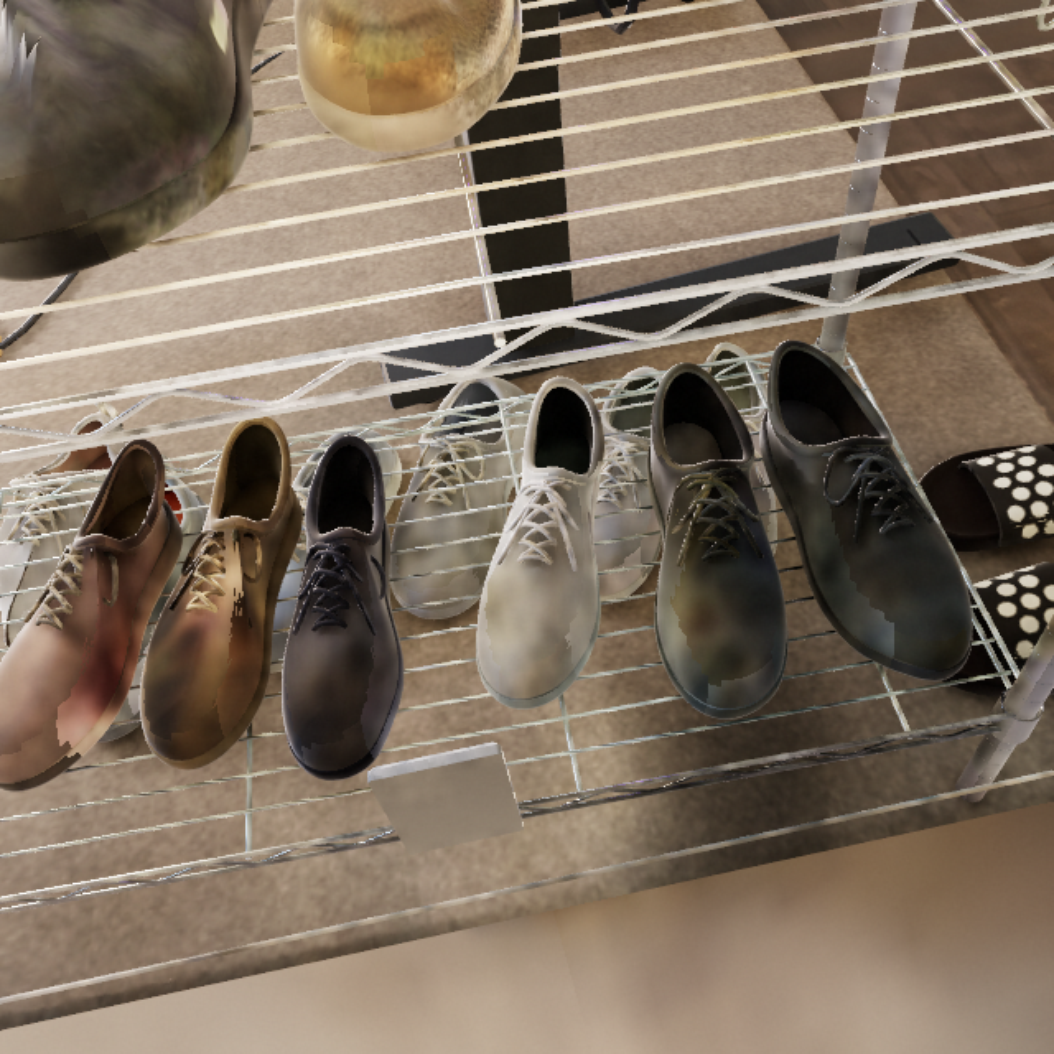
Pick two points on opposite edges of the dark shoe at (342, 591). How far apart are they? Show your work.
True size ≈ 27.0 cm
Edge pixels: (342, 436), (342, 778)
Size in pixels = 778 - 436 = 342 px
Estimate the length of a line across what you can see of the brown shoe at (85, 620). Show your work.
True size ≈ 8.7 cm
Edge pixels: (41, 596), (139, 650)
Size in pixels = sqrt((139 - 41)^2 + (650 - 596)^2) = 112 px
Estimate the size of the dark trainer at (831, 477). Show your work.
True size ≈ 27.7 cm
Edge pixels: (770, 361), (939, 679)
Size in pixels = sqrt((939 - 770)^2 + (679 - 361)^2) = 360 px
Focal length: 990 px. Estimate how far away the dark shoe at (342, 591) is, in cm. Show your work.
Depth = focal length * true size / size in pixels = 990 * 27.0 / 342 = 78.2 cm
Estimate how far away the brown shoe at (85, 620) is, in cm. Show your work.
Depth = focal length * true size / size in pixels = 990 * 8.7 / 112 = 76.9 cm
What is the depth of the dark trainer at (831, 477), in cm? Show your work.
Depth = focal length * true size / size in pixels = 990 * 27.7 / 360 = 76.2 cm
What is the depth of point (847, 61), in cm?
152.3
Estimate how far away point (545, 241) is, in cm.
101.5
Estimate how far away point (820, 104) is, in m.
1.447
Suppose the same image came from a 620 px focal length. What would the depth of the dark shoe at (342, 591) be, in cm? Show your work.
Depth = focal length * true size / size in pixels = 620 * 27.0 / 342 = 48.9 cm
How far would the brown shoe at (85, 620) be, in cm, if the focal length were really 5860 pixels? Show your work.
Depth = focal length * true size / size in pixels = 5860 * 8.7 / 112 = 455.2 cm
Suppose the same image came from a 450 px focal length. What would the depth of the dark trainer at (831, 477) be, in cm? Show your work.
Depth = focal length * true size / size in pixels = 450 * 27.7 / 360 = 34.6 cm
